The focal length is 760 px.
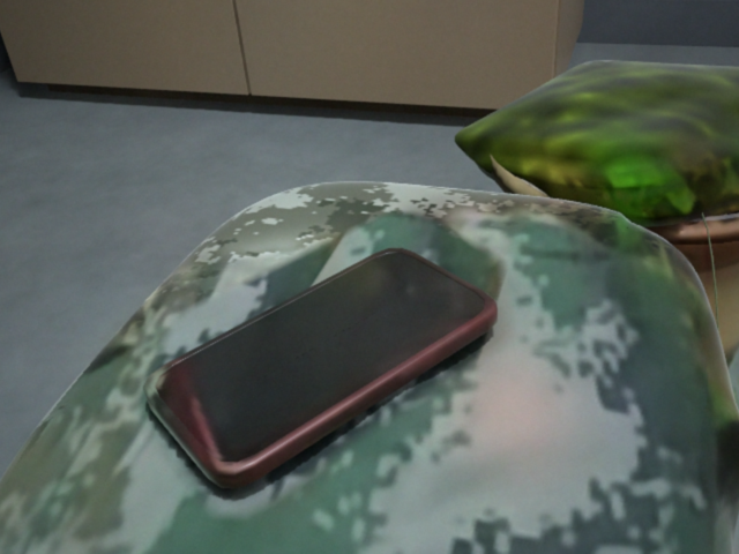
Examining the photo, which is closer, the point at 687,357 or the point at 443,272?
the point at 687,357

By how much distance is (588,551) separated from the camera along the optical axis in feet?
0.91

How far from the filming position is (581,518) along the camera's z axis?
28.7 cm

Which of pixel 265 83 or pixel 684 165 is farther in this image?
pixel 265 83

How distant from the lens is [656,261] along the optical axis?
0.42 metres

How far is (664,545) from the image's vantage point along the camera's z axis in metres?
0.29

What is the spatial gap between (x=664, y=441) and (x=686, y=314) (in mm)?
86

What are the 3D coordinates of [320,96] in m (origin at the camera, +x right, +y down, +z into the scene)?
(-0.088, -0.325, 1.374)

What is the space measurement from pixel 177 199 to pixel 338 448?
95.2cm

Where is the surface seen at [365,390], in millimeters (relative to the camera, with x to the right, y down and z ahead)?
(-2, 49, 329)

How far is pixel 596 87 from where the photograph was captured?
2.488ft

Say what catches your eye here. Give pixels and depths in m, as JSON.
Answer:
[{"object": "phone", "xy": [233, 402], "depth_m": 0.332}]

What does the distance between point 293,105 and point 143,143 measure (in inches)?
11.56

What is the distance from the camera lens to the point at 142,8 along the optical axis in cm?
138.6

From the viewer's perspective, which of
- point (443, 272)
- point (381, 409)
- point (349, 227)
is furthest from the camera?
point (349, 227)

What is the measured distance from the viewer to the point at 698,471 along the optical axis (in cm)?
32.5

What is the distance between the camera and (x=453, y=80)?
127.7cm
